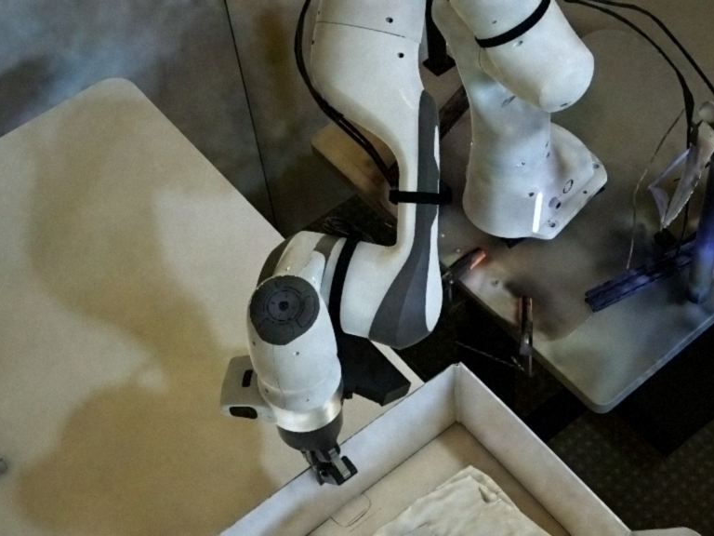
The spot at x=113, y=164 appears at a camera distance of 201cm.
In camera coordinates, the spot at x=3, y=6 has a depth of 217cm.
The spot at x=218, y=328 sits 180cm from the camera.
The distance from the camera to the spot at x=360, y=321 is 129cm.
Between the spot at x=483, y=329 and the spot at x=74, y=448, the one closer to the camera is the spot at x=74, y=448.
